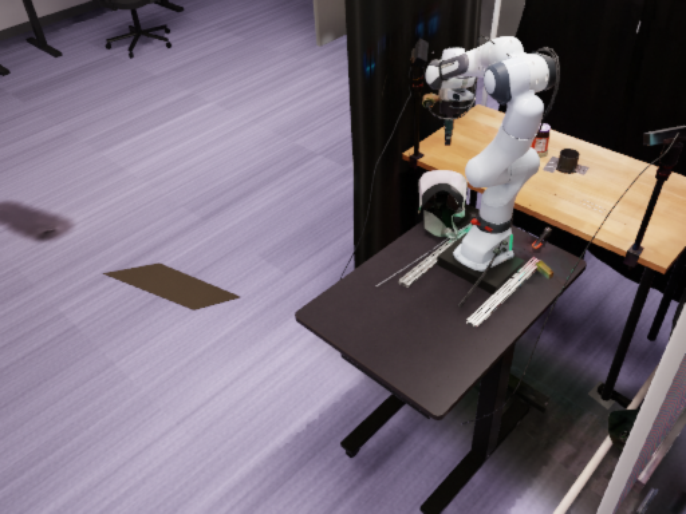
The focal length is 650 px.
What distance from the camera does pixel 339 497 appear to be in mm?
2599

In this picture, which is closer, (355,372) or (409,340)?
(409,340)

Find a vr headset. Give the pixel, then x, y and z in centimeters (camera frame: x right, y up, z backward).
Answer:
(458, 192), at (43.9, 24.6, -244.9)

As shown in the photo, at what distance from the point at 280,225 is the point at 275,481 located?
1.713m

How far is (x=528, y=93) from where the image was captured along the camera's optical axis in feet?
6.179

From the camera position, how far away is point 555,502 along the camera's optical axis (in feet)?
8.322

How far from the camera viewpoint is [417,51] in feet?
8.350

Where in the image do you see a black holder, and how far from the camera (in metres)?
[567, 154], 2.769 metres

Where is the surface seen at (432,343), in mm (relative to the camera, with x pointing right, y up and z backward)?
(287, -279, -2083)

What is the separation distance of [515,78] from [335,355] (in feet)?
5.663

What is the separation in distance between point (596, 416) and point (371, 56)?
1810 mm

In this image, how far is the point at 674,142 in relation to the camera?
2.026 meters

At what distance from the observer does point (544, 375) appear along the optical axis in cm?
300.4

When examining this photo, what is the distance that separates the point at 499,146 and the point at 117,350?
7.228 ft

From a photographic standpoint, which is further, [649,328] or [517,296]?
[649,328]

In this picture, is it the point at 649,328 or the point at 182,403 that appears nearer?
the point at 182,403

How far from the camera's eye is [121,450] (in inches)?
110.79

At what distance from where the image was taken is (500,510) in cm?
252.3

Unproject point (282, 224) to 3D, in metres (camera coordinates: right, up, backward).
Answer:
(-0.375, 0.202, -3.969)
